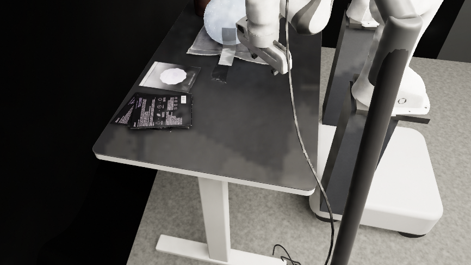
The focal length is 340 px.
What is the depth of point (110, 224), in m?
1.545
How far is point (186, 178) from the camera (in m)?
1.798
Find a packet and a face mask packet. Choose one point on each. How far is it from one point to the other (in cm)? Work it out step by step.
Packet: at (124, 118), depth ~ 98.8 cm
Face mask packet: at (151, 107), depth ~ 100.5 cm
Gap in the image plane ~ 8.2 cm
Depth gap = 100.5 - 98.8 = 1.7 cm
Straight-line distance = sqrt(gap in the image plane**2 + depth gap**2) = sqrt(8.2**2 + 1.7**2) = 8.4 cm
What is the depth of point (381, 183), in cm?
151.3
